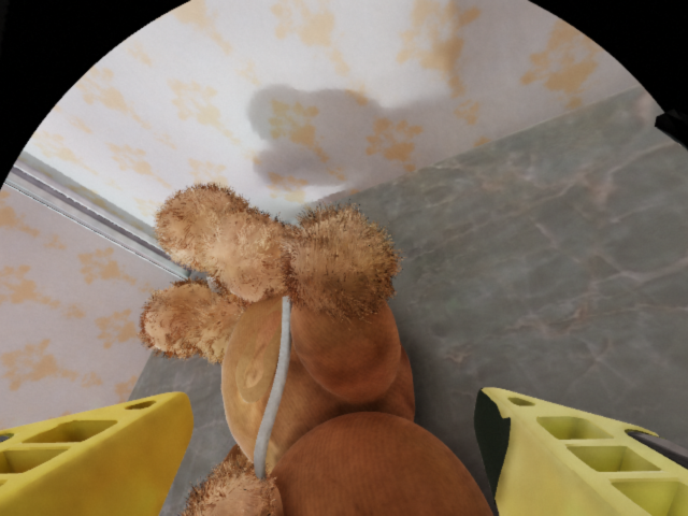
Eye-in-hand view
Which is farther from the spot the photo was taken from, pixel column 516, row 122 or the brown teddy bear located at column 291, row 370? pixel column 516, row 122
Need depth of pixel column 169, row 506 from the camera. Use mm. 275 mm
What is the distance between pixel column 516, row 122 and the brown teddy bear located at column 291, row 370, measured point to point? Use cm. 26.7 cm
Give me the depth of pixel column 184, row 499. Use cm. 26.9 cm
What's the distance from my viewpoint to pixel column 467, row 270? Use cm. 22.2 cm
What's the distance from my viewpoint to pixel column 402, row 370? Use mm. 177 mm
